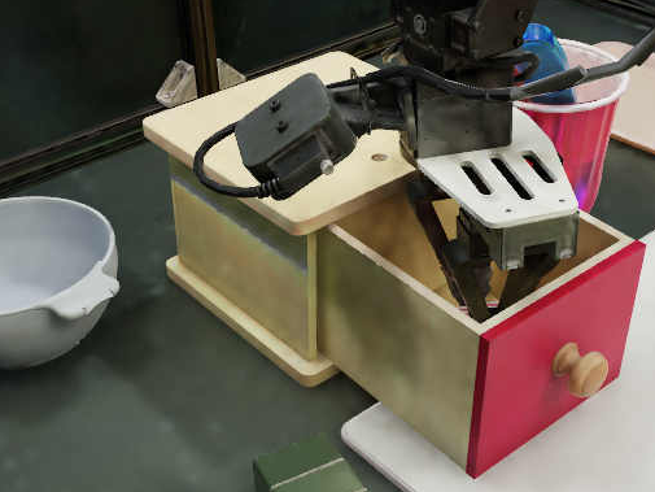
In terms of distance to the camera, which is greater: the green block at column 324, row 491 or point column 592, row 139?
(A) point column 592, row 139 (B) the green block at column 324, row 491
(A) point column 592, row 139
Determine whether point column 119, row 143 is positioned at a distance of less than 190 centimetres from the camera.
(A) Yes (B) No
(A) Yes
Does point column 12, row 162 appear closer to the camera than point column 110, row 401 in this picture?
(A) Yes (B) No
(B) No
